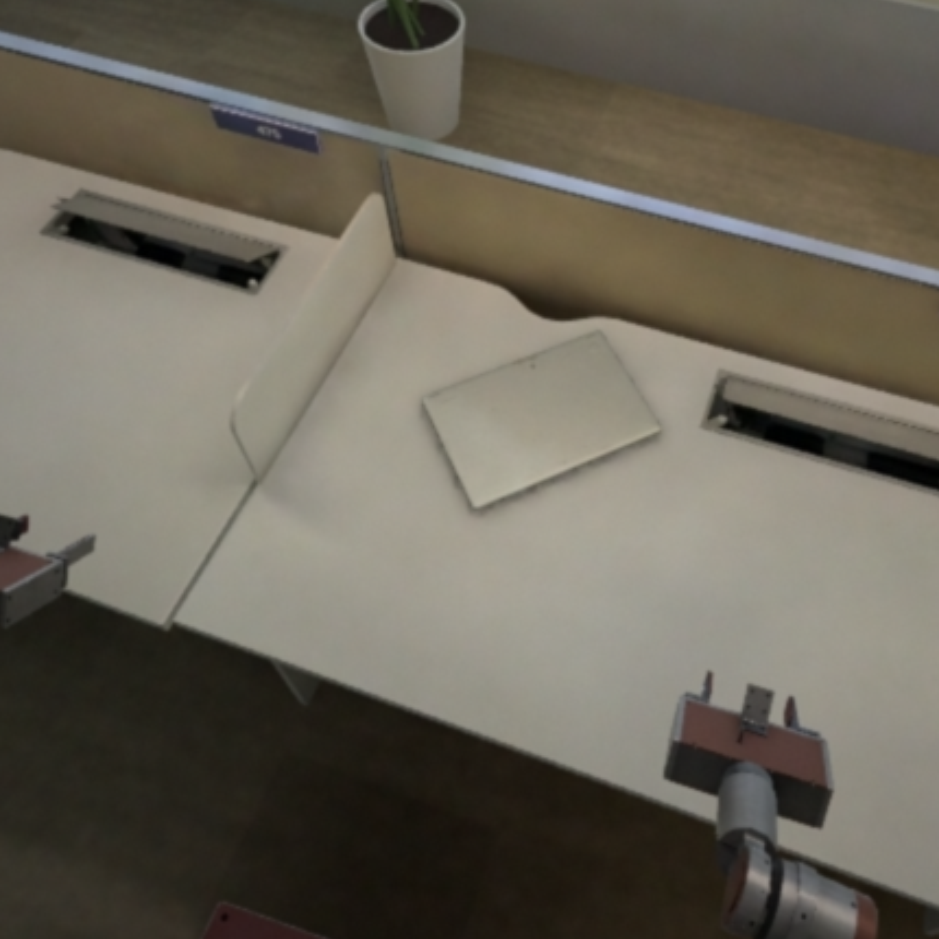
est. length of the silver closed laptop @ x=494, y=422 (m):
0.36
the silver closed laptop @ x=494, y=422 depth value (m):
1.63
